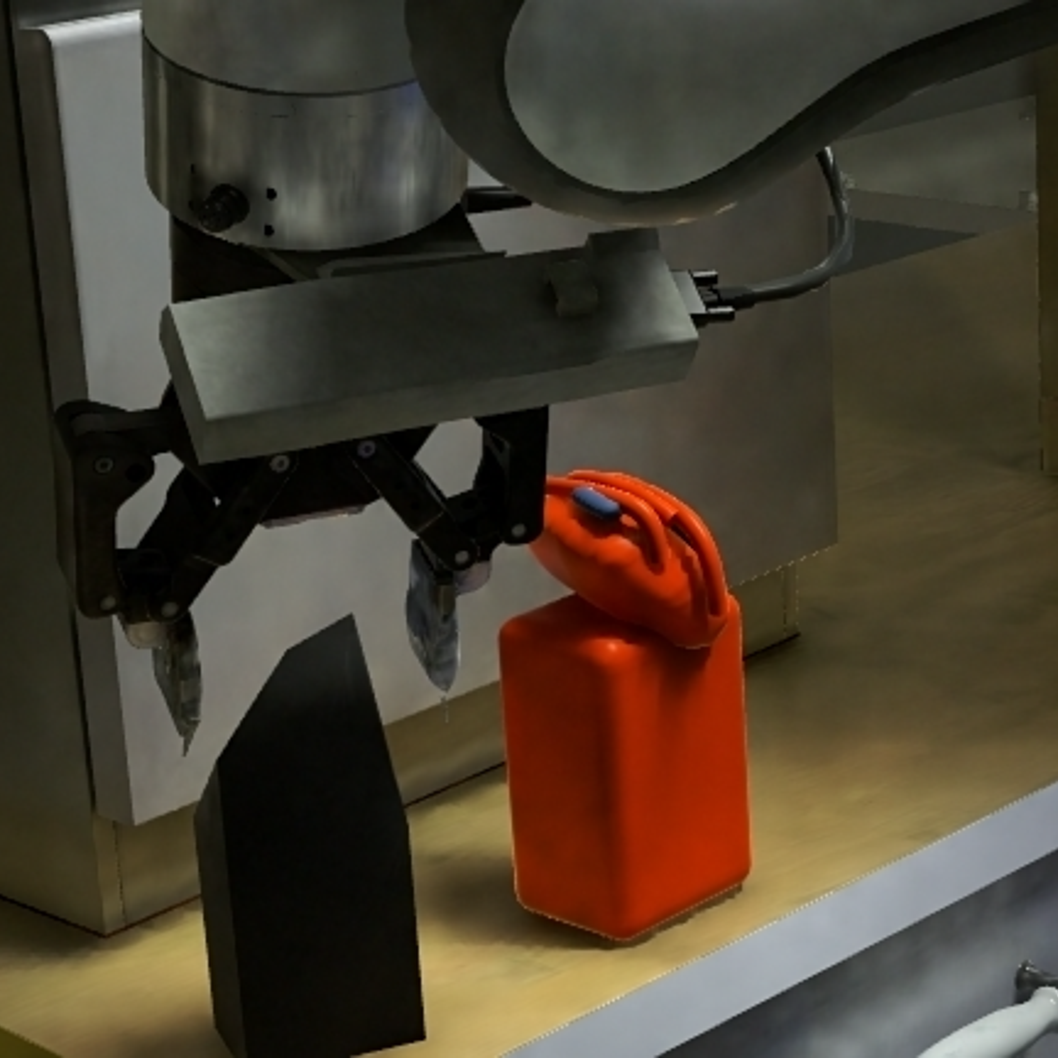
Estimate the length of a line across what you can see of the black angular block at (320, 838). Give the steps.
Real span ≈ 6.9 cm
Edge pixels: (196, 851), (408, 829)
Apparent span = √((408 - 196)² + (851 - 829)²) = 213 px
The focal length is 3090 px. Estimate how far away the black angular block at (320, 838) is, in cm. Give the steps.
Distance from the camera = focal length × real span / apparent span = 3090 × 6.9 / 213 = 100.1 cm
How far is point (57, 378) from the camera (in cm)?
100.5
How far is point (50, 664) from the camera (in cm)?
104.9
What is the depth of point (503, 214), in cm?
112.6
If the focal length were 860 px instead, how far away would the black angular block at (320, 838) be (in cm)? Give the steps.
Distance from the camera = focal length × real span / apparent span = 860 × 6.9 / 213 = 27.9 cm
